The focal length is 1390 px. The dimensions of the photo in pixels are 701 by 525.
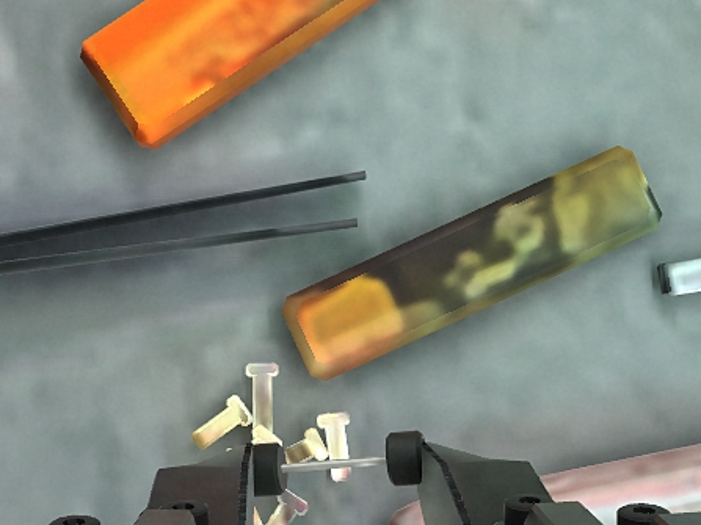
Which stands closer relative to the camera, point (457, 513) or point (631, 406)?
point (457, 513)

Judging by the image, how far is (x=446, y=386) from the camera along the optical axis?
27.7 centimetres

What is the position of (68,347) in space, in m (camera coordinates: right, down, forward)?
(-0.056, 0.017, 0.275)

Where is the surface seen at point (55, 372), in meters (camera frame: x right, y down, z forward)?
(-0.059, 0.022, 0.275)

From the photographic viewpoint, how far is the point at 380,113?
280 mm

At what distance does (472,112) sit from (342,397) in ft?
0.206

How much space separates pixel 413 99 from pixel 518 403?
0.064 meters

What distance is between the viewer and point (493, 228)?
0.269 m

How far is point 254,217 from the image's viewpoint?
278 millimetres

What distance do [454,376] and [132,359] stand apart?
0.064 metres

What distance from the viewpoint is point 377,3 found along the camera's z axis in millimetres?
281

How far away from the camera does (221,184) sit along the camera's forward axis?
27.8 centimetres

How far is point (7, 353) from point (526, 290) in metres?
0.104

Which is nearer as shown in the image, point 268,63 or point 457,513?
point 457,513

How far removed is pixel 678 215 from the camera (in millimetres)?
281

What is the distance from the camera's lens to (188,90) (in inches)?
10.50
